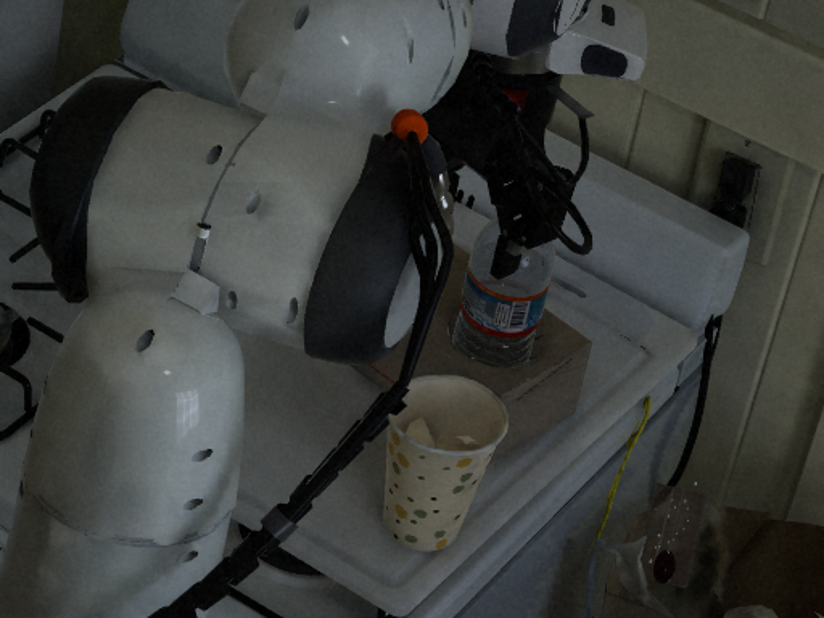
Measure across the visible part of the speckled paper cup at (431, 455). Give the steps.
True size ≈ 13.2 cm
Endpoints: (392, 538), (468, 378)
Size in the image = √((468 − 392)² + (538 − 378)²) = 177 px
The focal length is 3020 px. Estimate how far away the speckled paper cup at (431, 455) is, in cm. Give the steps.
Depth = focal length × true size ÷ size in the image = 3020 × 13.2 ÷ 177 = 225.2 cm
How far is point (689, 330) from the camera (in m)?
2.494
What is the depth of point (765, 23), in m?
2.429
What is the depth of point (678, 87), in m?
2.487
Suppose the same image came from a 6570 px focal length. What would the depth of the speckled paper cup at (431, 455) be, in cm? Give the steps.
Depth = focal length × true size ÷ size in the image = 6570 × 13.2 ÷ 177 = 490.0 cm
